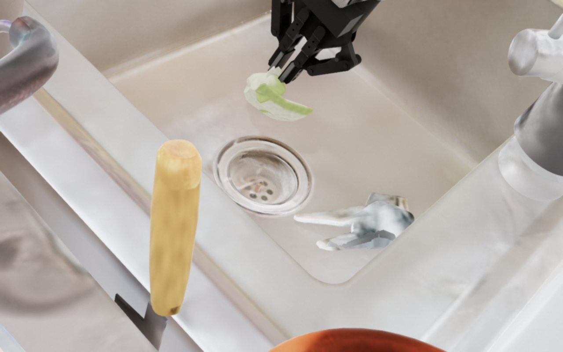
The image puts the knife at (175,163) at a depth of 298 millimeters.
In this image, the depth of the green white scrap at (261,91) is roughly 796 millimeters.
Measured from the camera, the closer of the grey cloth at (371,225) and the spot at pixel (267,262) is the spot at pixel (267,262).
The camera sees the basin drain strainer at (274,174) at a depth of 841 millimeters.
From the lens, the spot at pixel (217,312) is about 371 millimeters away.
